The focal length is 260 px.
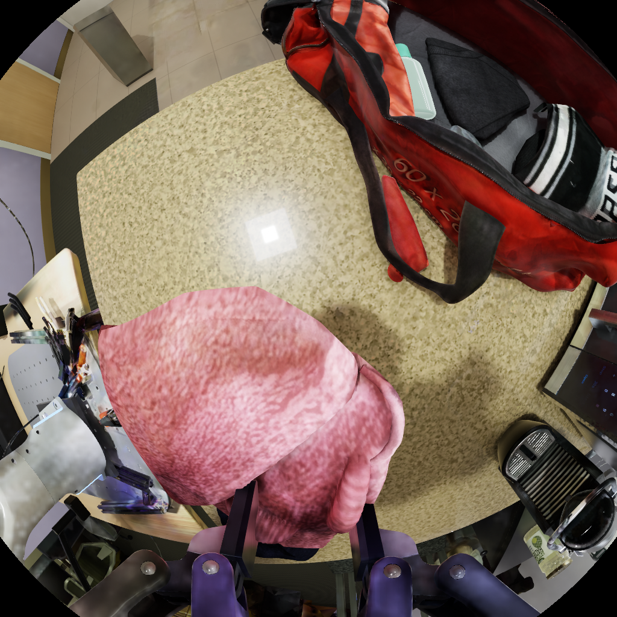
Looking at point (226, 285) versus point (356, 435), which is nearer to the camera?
point (356, 435)

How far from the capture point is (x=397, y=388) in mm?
294

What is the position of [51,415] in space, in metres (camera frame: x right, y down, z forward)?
(-0.446, 0.185, 0.276)

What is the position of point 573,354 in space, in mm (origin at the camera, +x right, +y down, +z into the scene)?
(365, 64, 229)

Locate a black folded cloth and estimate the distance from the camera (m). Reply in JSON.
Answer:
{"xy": [459, 75], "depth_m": 0.191}

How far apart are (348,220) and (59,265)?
1.565ft

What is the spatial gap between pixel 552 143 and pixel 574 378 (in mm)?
286

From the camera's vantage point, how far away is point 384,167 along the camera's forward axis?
25.3 cm

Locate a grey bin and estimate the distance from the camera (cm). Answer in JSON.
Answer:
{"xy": [140, 60], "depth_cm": 83.6}

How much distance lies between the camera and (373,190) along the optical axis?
0.787ft

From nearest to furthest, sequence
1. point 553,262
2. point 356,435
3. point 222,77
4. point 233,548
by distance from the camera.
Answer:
point 233,548, point 356,435, point 553,262, point 222,77

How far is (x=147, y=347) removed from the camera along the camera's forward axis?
7.4cm

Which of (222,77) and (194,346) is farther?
(222,77)

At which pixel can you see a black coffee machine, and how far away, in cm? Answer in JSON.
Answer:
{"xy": [549, 464], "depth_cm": 21.8}

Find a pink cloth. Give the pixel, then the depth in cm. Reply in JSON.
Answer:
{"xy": [237, 377], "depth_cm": 8.0}

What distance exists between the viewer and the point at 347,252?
10.71 inches

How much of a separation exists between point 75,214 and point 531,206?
79.44 inches

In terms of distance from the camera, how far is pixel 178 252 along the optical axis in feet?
0.931

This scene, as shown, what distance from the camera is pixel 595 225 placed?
0.346ft

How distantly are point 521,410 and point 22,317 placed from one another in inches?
37.69

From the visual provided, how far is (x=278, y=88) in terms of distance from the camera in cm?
24.2
